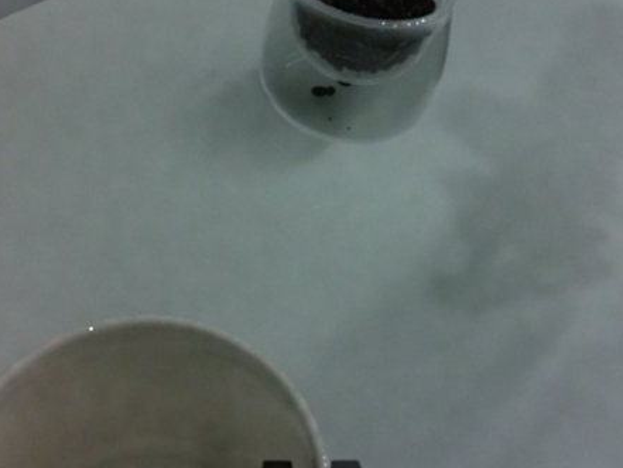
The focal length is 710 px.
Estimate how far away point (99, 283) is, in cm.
31.6
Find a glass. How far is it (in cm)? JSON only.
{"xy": [400, 74], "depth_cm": 35.7}
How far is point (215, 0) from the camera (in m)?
0.484
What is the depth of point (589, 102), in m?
0.459
